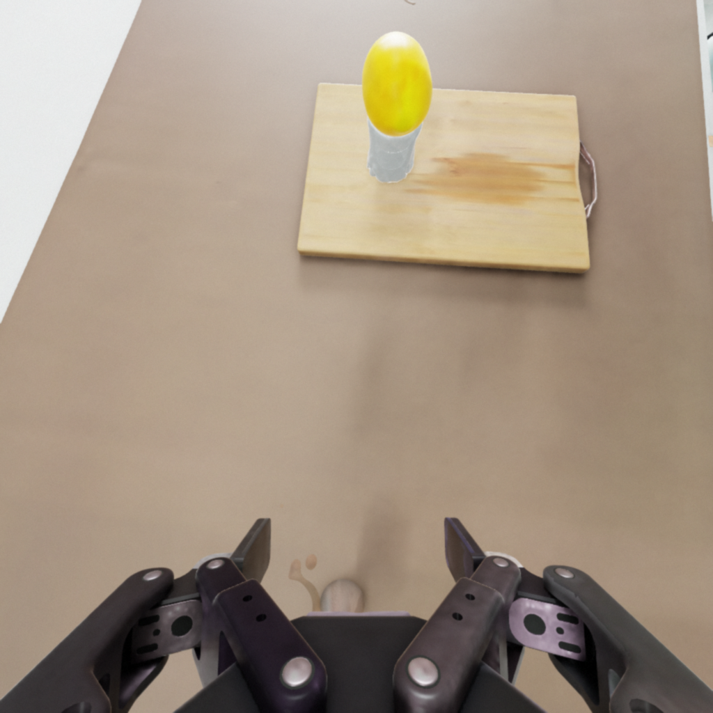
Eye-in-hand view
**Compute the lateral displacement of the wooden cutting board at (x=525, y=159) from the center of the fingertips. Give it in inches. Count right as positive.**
8.0

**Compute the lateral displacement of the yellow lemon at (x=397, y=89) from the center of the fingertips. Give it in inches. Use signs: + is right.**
1.3

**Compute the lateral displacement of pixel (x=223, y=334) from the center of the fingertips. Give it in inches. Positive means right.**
-5.9

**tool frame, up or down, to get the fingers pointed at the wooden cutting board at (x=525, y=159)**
up

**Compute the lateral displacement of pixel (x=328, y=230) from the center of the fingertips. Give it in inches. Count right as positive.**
-1.3

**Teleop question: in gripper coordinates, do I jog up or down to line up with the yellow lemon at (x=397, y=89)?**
up

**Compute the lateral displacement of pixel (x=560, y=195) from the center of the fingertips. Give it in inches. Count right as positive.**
9.4

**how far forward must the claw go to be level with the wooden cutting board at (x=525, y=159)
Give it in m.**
0.167

